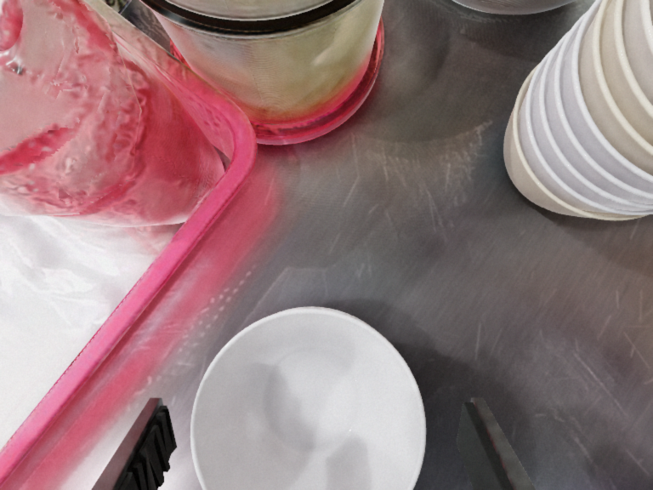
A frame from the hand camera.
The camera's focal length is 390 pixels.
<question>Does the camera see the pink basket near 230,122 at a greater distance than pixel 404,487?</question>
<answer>yes</answer>
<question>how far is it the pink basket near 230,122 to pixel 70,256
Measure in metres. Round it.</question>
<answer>0.12 m</answer>
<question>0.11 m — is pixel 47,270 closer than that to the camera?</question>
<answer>no</answer>
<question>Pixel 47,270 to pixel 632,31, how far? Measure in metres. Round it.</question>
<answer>0.28 m</answer>
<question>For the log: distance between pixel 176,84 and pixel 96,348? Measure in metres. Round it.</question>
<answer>0.13 m</answer>
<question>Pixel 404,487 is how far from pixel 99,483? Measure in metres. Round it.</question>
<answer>0.11 m</answer>
